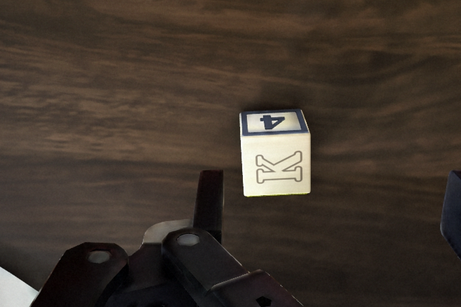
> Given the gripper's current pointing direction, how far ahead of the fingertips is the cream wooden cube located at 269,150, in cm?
About 5.4 centimeters, forward only.
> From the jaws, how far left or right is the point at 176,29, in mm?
Something like 54 millimeters to the left.
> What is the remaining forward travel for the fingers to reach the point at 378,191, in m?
0.086 meters or so.
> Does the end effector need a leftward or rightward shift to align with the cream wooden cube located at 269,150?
For the cream wooden cube located at 269,150, it's left.
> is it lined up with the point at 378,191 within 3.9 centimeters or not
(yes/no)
No.
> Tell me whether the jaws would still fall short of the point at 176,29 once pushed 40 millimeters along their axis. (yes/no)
Yes.
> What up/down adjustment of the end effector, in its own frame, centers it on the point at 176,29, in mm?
The up/down offset of the point at 176,29 from the tool axis, in gripper coordinates, is 38 millimeters up.
